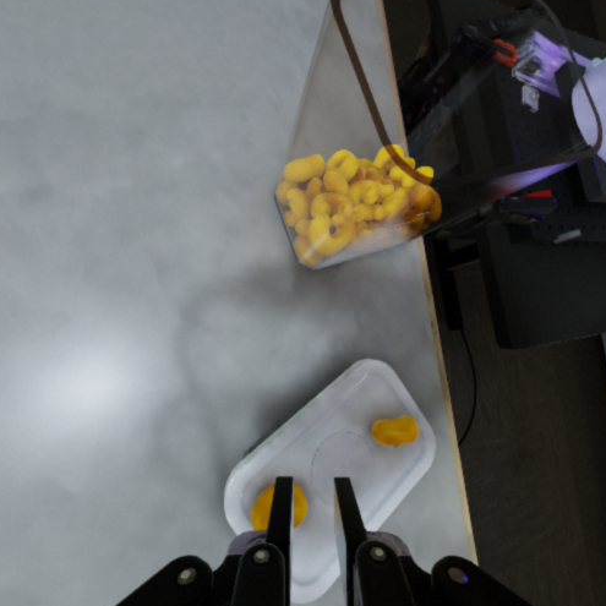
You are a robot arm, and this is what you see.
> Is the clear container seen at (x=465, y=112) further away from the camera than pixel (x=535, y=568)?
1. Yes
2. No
2
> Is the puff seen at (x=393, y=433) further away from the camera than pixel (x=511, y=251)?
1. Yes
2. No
2
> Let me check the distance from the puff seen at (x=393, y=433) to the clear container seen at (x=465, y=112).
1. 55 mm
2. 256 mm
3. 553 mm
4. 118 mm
2
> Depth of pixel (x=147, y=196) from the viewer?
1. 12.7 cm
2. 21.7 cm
2
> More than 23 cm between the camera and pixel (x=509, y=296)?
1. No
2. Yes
2
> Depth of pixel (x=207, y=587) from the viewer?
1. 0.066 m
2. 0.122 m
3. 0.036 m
1
